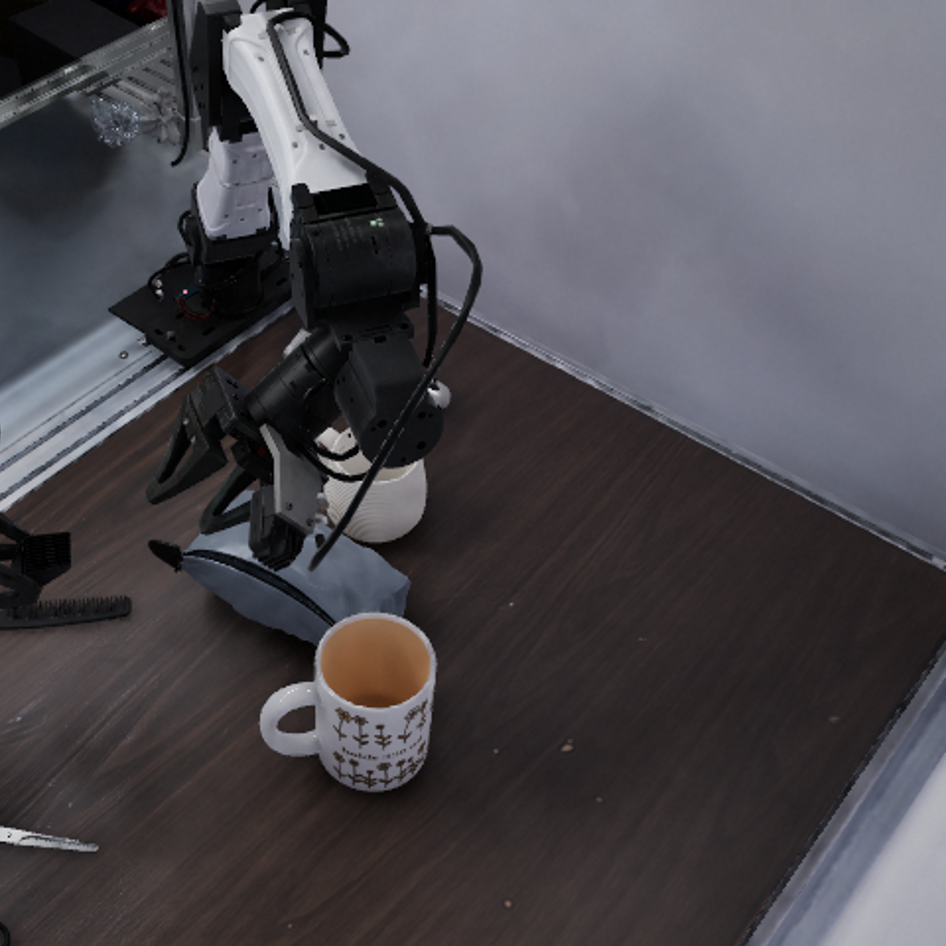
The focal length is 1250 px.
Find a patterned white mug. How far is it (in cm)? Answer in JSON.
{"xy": [377, 734], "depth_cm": 88.4}
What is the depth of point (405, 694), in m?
0.977
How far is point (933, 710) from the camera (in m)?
1.013
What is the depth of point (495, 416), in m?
1.226
